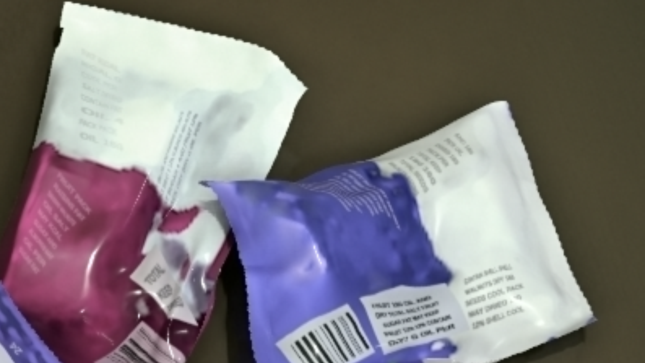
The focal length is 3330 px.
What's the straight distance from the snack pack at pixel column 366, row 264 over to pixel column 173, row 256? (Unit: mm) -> approximately 55 millimetres
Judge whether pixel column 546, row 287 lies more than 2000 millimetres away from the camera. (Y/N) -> N
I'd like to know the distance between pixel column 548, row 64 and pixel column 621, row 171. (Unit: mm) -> approximately 40 millimetres
